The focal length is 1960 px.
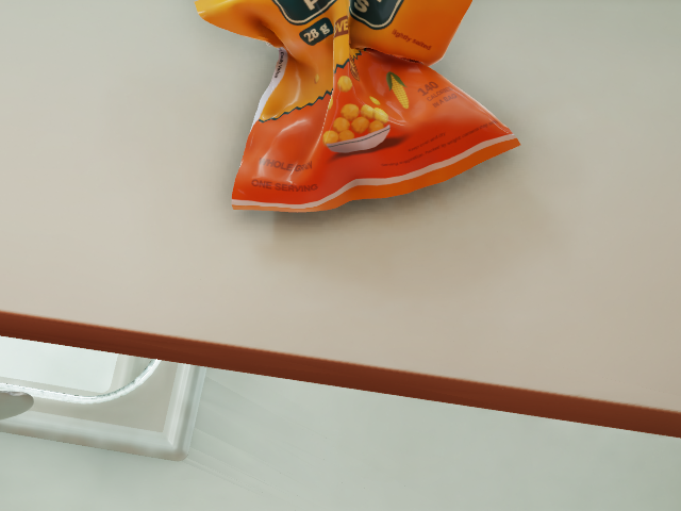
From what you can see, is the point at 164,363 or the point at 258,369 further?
the point at 164,363

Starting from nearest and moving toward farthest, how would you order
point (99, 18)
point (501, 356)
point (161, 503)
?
point (501, 356)
point (99, 18)
point (161, 503)

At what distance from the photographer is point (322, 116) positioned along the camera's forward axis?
79.1cm

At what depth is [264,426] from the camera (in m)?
1.31

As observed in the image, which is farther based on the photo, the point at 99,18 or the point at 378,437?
the point at 378,437

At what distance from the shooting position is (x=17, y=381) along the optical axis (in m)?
1.44

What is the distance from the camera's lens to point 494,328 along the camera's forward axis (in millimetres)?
792

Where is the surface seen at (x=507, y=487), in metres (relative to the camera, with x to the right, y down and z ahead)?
(0.110, 0.153, 1.295)

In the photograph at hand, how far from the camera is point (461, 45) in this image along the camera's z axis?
2.770ft

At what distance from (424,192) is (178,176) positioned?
0.10 metres

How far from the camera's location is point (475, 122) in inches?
31.06

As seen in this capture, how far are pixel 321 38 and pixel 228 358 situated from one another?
135mm

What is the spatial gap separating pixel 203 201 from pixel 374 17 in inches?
4.08

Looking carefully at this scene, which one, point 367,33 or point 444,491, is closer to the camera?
point 367,33

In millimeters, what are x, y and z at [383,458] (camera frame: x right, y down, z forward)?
(29, 135, 1302)

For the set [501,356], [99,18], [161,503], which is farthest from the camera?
[161,503]

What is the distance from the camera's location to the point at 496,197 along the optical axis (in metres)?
0.82

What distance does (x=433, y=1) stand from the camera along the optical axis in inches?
31.12

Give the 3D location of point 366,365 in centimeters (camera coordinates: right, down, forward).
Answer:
(1.0, 4.4, 78.5)

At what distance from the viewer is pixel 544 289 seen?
0.80m

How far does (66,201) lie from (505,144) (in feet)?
0.60

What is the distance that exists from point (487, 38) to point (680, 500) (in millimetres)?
540

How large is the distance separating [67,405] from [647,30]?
1.949 ft
